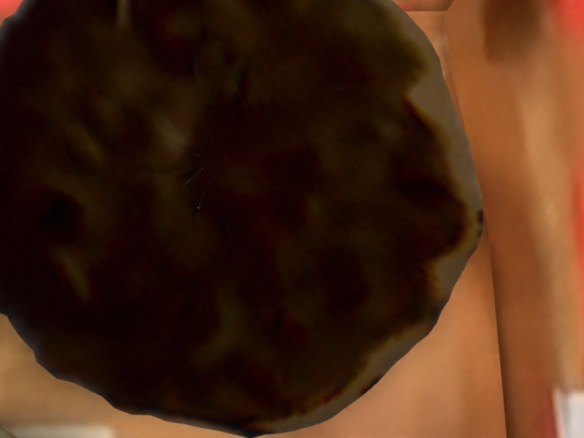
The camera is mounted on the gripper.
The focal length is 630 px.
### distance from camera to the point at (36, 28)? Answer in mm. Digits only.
83

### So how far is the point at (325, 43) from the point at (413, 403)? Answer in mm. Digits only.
71

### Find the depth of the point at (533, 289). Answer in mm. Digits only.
115

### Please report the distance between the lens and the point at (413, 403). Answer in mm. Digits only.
119

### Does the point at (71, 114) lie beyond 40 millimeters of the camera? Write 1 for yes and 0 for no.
1

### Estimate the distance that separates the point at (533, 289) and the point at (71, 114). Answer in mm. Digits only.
84

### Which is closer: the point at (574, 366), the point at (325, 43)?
point at (325, 43)

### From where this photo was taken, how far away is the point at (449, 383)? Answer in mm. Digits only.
119

